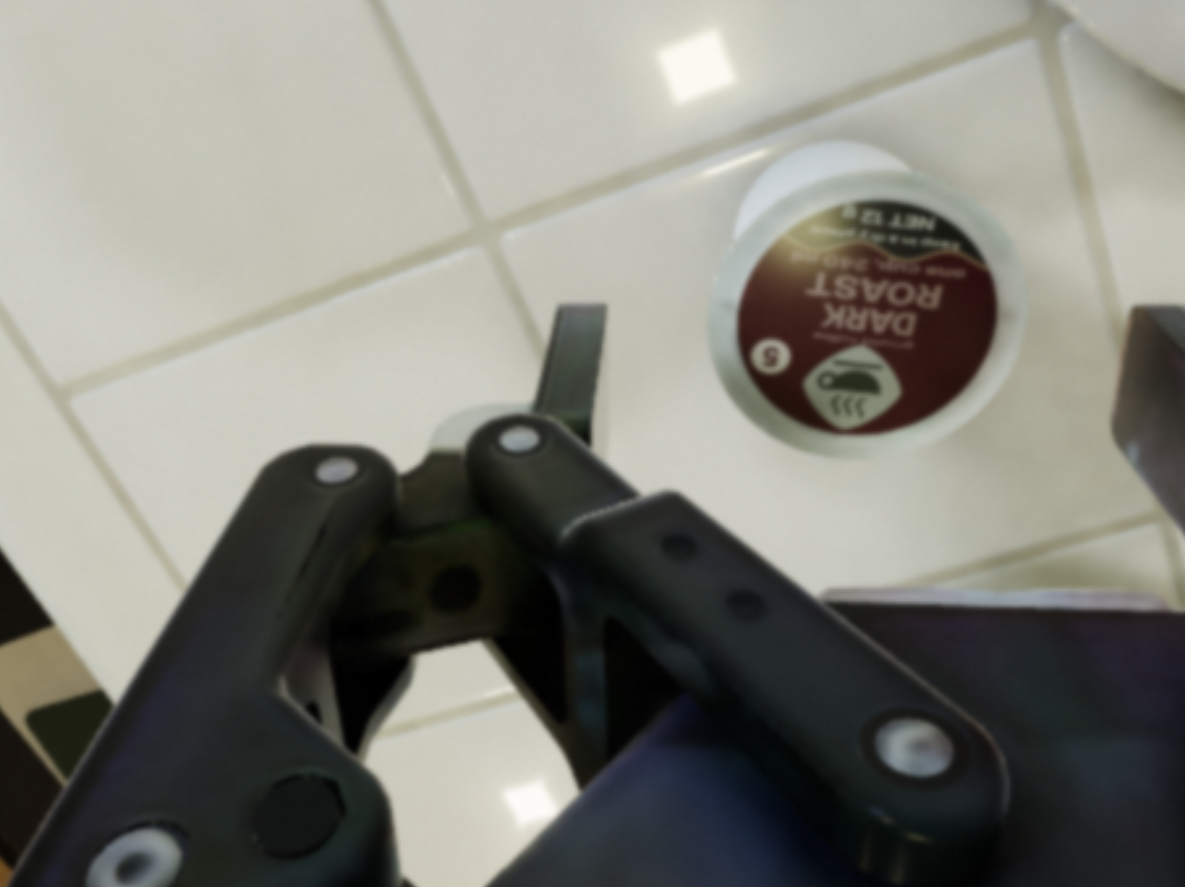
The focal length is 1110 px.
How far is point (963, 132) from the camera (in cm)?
20.9
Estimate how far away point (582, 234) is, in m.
0.222
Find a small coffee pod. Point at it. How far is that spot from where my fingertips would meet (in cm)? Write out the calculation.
Where the fingertips would meet: pixel (849, 337), depth ~ 17.0 cm
Small coffee pod: pixel (893, 270), depth ~ 17.2 cm
Ahead = object depth - fingertip depth = 17.2 - 17.0 = 0.2 cm
Right of the fingertips ~ 0.7 cm
Down from the fingertips ~ -1.0 cm
Distance = sqrt(ahead**2 + right**2 + down**2) = sqrt(0.2**2 + 0.7**2 + (-1.0)**2) = 1.2 cm
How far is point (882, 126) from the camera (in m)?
0.210
